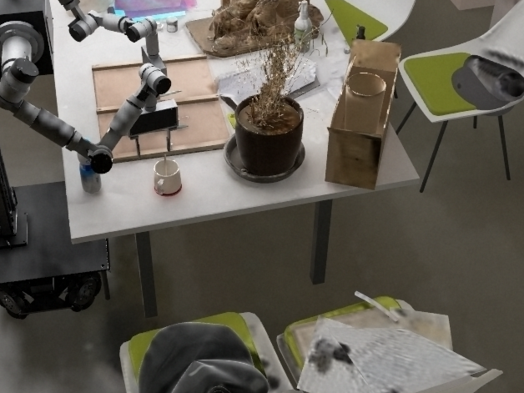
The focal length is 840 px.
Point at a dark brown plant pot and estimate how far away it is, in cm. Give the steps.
Position in the image: (273, 149)
Edges: (256, 174), (291, 31)
Size in the image = √((291 − 256)² + (174 − 31)²) = 147 px
Real size ≈ 49.3 cm
Depth = focal length × real size / size in the image = 840 × 49.3 / 147 = 281.7 cm
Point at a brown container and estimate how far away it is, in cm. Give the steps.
Position in the image: (368, 110)
Edges: (345, 99), (382, 104)
Size in the image = √((382 − 345)² + (104 − 99)²) = 37 px
Real size ≈ 11.7 cm
Depth = focal length × real size / size in the image = 840 × 11.7 / 37 = 265.6 cm
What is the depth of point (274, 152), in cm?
269.7
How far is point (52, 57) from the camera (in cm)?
259.8
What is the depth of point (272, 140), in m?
2.66
